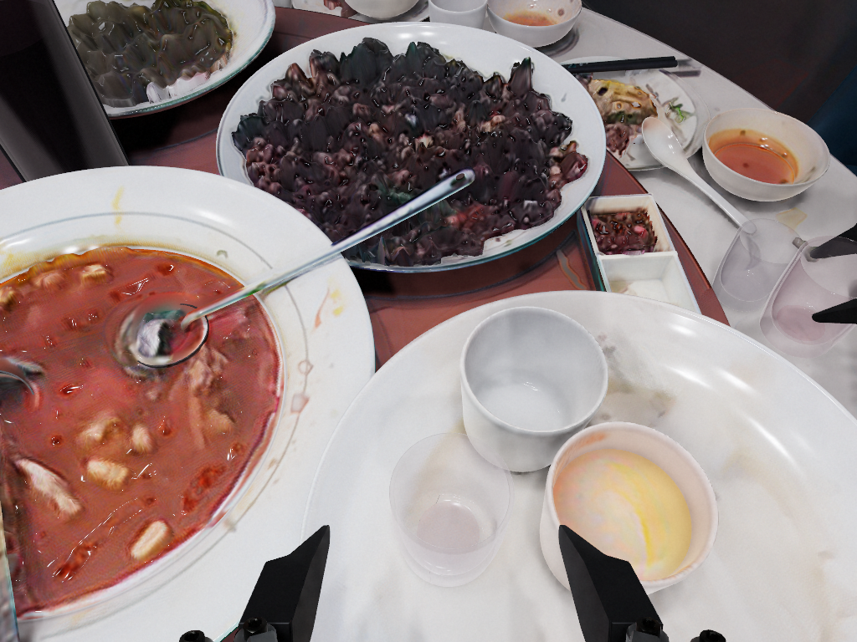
State the gripper-frame displacement from the fingertips to the spot at pixel <54, 220>. (Unit: centimeters) Use signs: + is right and down and forward.

(-28.9, -9.3, 29.0)

Current distance from fingertips to the small glass near <447, 482>? (Unit: centimeters)

11.7

Distance of the spot at pixel <441, 185> from the gripper fingertips? (Unit: centimeters)

28.3

find the forward offset of the spot at pixel <103, 462> from the fingertips along the tool axis
(Unit: centimeters)

16.4

Am I to the right of the spot at pixel <103, 462>, meaning I should slide left?

yes

